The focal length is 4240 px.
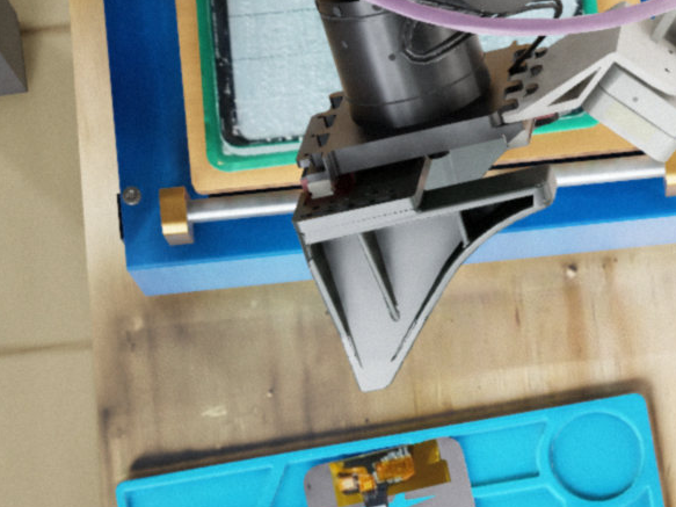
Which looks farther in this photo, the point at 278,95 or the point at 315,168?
the point at 278,95

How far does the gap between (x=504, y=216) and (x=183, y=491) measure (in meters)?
0.324

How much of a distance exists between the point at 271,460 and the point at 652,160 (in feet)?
0.759

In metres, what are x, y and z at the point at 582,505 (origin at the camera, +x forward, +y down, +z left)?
(1.874, 0.111, -0.108)

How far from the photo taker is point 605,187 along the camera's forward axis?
1.809 m

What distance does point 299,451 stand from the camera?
6.182ft

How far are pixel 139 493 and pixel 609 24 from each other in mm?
436

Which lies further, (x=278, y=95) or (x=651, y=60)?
(x=278, y=95)

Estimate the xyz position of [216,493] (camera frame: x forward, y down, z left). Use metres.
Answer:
(1.887, 0.107, 0.054)

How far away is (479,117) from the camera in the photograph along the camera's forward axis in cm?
162.5

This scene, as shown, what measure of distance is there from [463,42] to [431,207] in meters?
0.064

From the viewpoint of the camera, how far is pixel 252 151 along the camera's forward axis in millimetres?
1789

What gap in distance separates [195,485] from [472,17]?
0.410 m

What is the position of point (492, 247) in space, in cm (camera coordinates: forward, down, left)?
(184.8, -0.3, -6.7)

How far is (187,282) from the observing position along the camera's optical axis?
1.866 metres

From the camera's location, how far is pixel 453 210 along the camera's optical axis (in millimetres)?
1616

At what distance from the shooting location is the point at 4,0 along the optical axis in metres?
2.684

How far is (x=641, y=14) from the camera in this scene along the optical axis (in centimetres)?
154.9

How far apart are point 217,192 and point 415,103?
183mm

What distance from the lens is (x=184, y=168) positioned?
5.972 feet

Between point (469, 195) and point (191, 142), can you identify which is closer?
point (469, 195)
